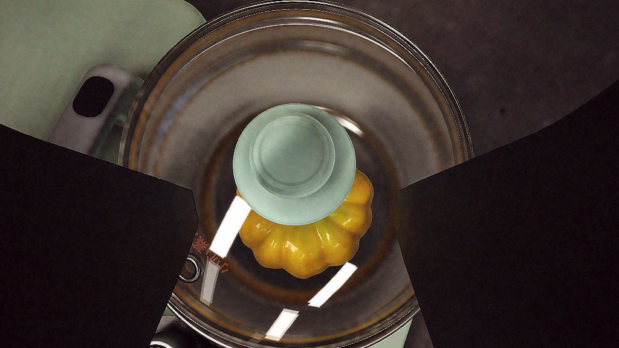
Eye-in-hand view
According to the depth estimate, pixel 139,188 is 75 mm from the camera.
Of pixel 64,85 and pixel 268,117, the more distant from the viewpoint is pixel 64,85.
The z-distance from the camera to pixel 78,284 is 58 mm.
